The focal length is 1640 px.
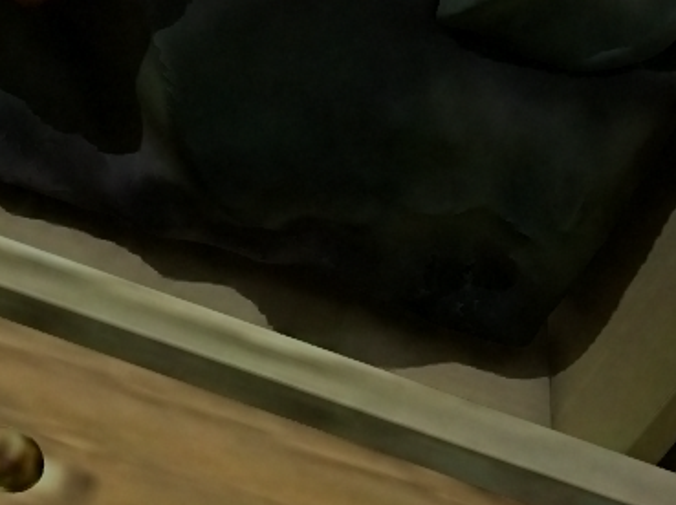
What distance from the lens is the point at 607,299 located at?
60.7cm

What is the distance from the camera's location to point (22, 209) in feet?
1.905

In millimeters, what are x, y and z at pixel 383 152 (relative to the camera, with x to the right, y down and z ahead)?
(14, -32, 520)

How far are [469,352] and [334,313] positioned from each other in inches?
2.18

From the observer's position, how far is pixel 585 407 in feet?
1.940

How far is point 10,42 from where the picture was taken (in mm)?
545

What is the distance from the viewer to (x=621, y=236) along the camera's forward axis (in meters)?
0.615

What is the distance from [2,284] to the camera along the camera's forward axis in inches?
17.20

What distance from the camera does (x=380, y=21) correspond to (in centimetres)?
50.5

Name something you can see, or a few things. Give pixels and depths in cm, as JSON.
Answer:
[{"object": "dark cloth", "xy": [341, 72], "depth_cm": 50.3}]

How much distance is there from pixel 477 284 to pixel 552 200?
0.169 ft

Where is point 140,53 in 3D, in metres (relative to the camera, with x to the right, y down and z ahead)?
(-0.062, -0.063, 0.514)

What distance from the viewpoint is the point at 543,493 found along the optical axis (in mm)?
474
